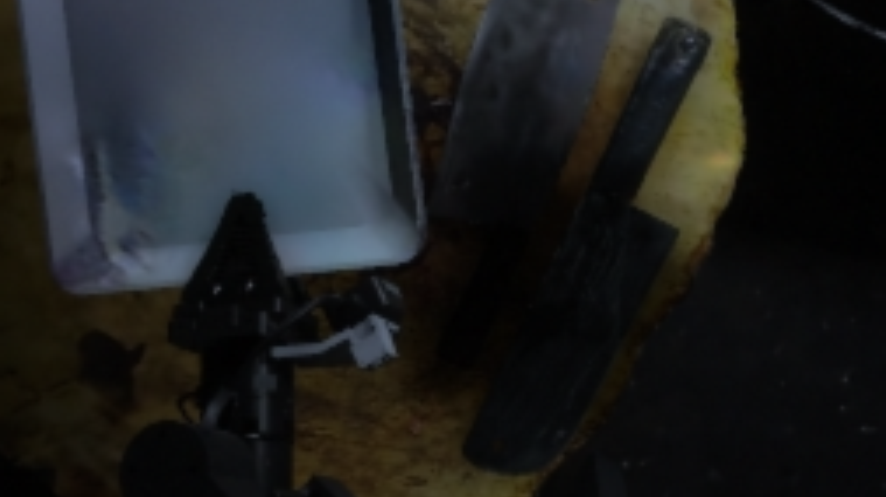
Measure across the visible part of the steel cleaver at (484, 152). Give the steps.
Actual span ≈ 9.3 cm
Endpoints: (444, 139), (559, 177)
Span in pixels = √((559 - 444)² + (177 - 139)²) = 121 px
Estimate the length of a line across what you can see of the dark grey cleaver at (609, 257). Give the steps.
Actual span ≈ 7.8 cm
Endpoints: (563, 235), (654, 278)
Span in pixels = √((654 - 563)² + (278 - 235)²) = 101 px
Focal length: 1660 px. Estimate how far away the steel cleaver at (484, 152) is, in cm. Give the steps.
Depth = focal length · actual span / span in pixels = 1660 · 9.3 / 121 = 127.6 cm
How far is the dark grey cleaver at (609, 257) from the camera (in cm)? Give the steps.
Depth = focal length · actual span / span in pixels = 1660 · 7.8 / 101 = 128.2 cm
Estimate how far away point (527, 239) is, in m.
1.26
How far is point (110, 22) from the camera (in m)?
1.07
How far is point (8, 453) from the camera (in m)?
1.27
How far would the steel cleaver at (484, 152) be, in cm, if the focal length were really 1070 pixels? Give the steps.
Depth = focal length · actual span / span in pixels = 1070 · 9.3 / 121 = 82.2 cm
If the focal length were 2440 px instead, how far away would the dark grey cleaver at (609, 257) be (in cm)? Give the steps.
Depth = focal length · actual span / span in pixels = 2440 · 7.8 / 101 = 188.4 cm
